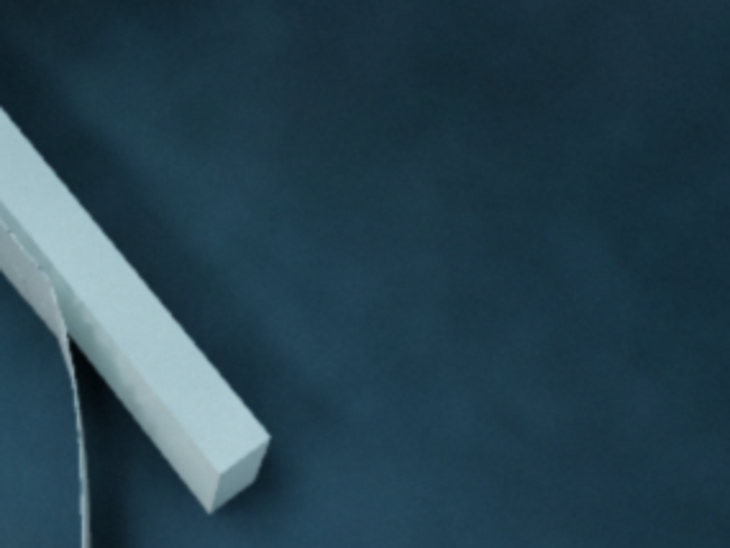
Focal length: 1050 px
- straight-line distance pixel (103,252) to pixel (137,416) (centimetres): 2
- estimated depth of pixel (103,252) (centimetres): 12
- pixel (221,393) distance to camera (centimetres): 12
- pixel (1,116) depth (from camera) (centimetres): 13
